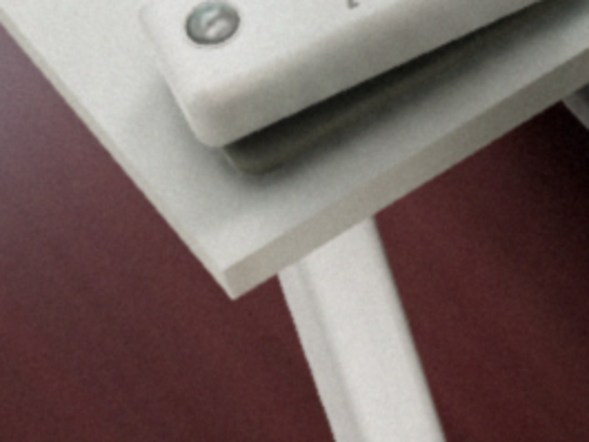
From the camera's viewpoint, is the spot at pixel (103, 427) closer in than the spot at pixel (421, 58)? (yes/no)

no

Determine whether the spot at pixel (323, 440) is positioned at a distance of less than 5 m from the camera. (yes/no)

yes

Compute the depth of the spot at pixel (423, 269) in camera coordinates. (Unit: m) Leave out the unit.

2.80

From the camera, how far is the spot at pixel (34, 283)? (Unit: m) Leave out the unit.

2.85

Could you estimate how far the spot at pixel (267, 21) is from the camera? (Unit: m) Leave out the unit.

1.90

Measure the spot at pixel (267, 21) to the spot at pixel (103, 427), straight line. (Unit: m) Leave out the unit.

0.91

